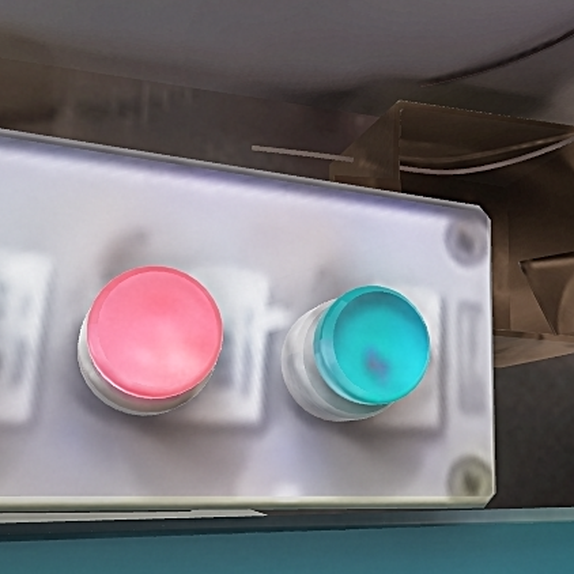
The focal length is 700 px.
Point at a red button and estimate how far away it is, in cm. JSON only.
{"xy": [150, 313], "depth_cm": 12.6}
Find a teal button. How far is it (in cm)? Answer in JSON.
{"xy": [348, 340], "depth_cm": 13.9}
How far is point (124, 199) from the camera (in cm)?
15.0
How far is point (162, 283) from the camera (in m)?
0.128
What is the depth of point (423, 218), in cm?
17.5
